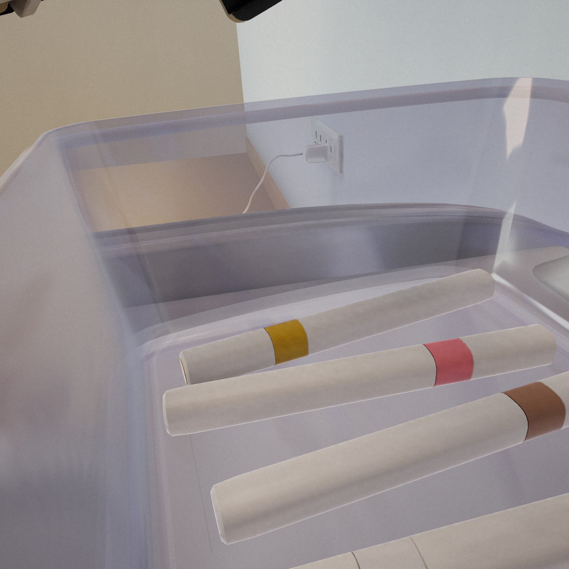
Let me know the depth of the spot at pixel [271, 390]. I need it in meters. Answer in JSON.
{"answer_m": 0.139}
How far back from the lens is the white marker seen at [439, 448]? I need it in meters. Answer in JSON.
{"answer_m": 0.118}
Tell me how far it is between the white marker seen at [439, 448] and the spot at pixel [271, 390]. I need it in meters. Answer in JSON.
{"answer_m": 0.048}
